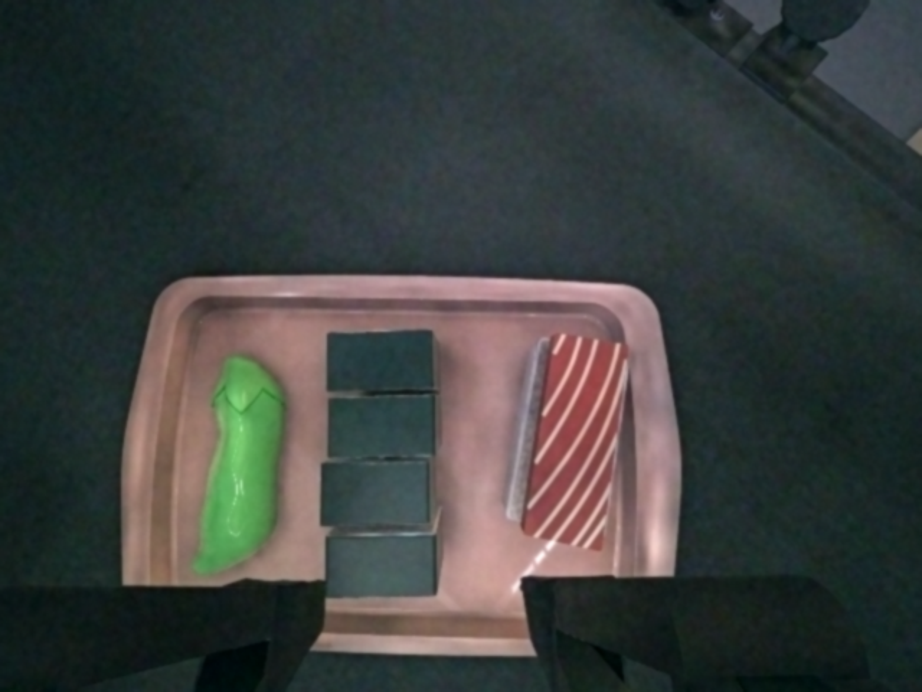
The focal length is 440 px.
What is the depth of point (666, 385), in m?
0.180
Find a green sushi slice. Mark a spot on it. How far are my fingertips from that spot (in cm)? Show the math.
Where the fingertips would meet: at (423, 590), depth ≈ 11.9 cm
Green sushi slice: at (406, 437), depth ≈ 15.0 cm
Forward = object depth - fingertip depth = 15.0 - 11.9 = 3.1 cm
Right of the fingertips ≈ -0.8 cm
Down from the fingertips ≈ -3.5 cm
Distance = sqrt(forward^2 + right^2 + down^2) = sqrt(3.1^2 + (-0.8)^2 + (-3.5)^2) = 4.7 cm
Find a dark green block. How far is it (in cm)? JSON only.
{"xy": [359, 365], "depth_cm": 15.3}
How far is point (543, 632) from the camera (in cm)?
9.6
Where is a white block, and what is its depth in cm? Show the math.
Position in the image: (517, 499)
Edge pixels: (509, 518), (538, 340)
Apparent span = sqrt((538 - 509)^2 + (518 - 340)^2) = 180 px
Real span ≈ 6.8 cm
Depth = focal length * real span / apparent span = 440 * 6.8 / 180 = 16.6 cm
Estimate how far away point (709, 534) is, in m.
0.183
